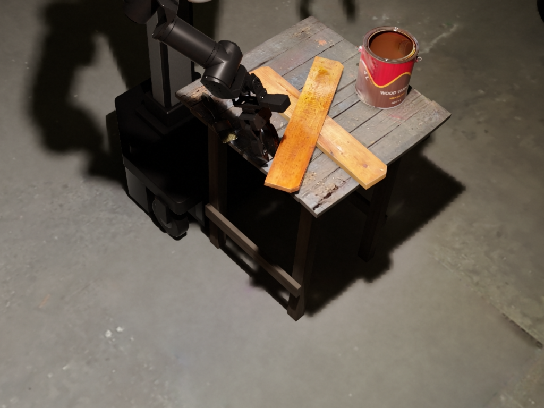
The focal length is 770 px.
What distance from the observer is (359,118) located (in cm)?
241.8

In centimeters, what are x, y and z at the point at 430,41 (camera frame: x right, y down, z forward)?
(80.4, -82.3, 391.5)

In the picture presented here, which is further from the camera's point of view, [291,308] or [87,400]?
[291,308]

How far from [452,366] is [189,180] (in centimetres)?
118.4

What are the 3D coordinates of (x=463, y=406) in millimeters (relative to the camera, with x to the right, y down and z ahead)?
(672, 711, 2711)

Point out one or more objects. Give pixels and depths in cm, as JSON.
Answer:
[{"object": "wooden plank", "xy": [320, 86], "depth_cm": 243.6}, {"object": "varnish can", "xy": [396, 63], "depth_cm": 229.8}]

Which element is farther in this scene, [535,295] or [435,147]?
[435,147]

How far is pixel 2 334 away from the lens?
2785 millimetres

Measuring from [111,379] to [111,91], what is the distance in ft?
4.735

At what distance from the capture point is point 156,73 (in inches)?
112.85

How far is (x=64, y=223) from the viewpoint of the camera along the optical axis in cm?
310.1

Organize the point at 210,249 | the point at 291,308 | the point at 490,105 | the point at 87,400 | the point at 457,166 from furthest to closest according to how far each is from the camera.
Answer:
the point at 490,105
the point at 457,166
the point at 210,249
the point at 291,308
the point at 87,400

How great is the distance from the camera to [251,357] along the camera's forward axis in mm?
2783

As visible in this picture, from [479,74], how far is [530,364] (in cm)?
155.5

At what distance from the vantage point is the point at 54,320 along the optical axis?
9.294ft

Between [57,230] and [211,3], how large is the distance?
61.86 inches

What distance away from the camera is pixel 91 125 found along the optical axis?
11.278 ft

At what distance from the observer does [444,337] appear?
2877mm
